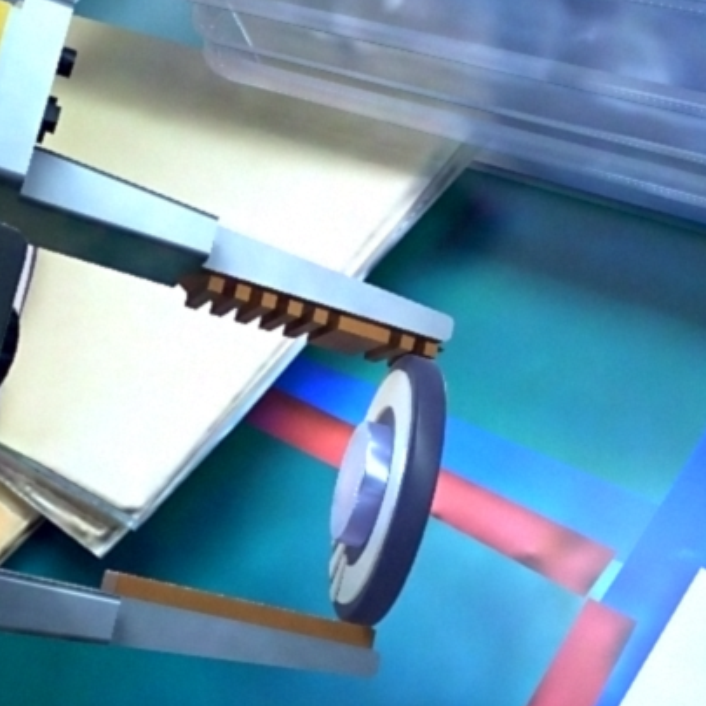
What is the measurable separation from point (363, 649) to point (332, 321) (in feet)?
0.159

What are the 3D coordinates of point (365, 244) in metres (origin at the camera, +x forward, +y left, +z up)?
(0.442, -0.004, 0.036)

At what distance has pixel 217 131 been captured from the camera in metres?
0.507

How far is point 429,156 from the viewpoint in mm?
457

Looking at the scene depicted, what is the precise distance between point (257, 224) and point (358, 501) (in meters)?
0.287

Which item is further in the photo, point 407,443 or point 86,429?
point 86,429

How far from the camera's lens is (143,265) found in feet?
0.642

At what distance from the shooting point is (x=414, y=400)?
0.187 meters

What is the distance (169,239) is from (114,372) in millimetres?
271

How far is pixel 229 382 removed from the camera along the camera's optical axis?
42.5 cm

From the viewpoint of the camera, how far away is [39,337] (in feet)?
1.544

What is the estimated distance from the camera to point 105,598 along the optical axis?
0.173 meters

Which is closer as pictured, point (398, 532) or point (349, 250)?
point (398, 532)

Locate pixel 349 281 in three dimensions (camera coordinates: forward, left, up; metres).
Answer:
(0.195, 0.000, 0.011)

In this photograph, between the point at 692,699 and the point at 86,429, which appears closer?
the point at 692,699

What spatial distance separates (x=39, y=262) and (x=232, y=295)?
1.058 feet

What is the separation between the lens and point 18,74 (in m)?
0.171
